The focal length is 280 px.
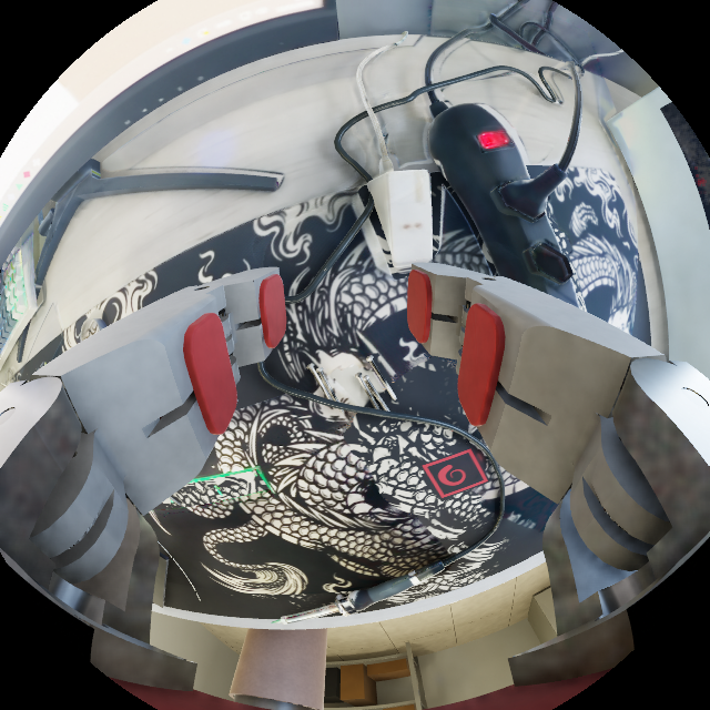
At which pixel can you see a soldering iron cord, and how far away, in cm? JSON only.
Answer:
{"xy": [482, 540], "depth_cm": 20.4}

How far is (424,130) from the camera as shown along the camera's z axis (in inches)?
6.52

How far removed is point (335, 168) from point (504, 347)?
181 mm

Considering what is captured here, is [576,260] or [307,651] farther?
[307,651]

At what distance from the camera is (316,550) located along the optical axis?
0.21m

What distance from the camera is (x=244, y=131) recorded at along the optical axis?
16.3 cm

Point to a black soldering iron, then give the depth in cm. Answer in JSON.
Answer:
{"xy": [372, 596], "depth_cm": 19.7}

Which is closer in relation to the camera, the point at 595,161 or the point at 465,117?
the point at 465,117

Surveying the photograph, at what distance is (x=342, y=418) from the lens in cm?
19.0

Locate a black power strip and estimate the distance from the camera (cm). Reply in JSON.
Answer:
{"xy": [530, 252], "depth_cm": 13.4}

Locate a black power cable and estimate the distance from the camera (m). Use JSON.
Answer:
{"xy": [569, 155], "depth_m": 0.083}

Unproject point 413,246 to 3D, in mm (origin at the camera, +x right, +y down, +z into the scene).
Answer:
(34, -63, 153)

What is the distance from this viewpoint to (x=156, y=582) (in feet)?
0.69

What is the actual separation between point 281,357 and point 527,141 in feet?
0.93

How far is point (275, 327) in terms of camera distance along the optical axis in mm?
121

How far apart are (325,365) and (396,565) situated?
0.20 m

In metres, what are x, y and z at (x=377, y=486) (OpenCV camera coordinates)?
(0.017, 0.101, 0.198)

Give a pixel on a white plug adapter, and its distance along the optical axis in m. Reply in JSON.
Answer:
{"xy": [413, 201], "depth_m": 0.142}

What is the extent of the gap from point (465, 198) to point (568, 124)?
0.20m

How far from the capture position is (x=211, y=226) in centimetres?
17.3

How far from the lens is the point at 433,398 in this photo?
18.9 cm

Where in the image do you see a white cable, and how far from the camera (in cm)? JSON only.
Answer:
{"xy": [359, 77], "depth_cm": 13.5}

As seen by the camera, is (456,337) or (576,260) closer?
(456,337)
